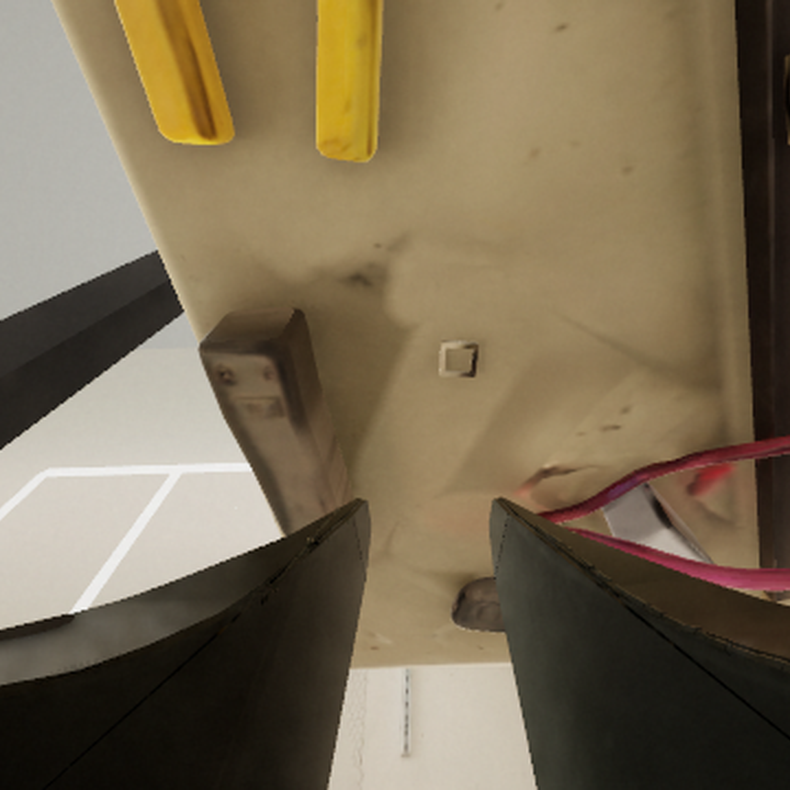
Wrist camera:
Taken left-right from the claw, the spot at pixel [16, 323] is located 33.1 centimetres left.
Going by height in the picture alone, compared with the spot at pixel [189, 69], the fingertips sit lower.
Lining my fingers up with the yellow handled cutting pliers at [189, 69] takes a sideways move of 5.2 centimetres left.
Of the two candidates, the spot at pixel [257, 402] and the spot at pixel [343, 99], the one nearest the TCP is the spot at pixel [257, 402].
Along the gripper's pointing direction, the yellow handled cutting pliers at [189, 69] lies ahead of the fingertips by 4.7 centimetres.
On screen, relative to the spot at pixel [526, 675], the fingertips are higher.
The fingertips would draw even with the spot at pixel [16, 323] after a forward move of 23.0 centimetres.
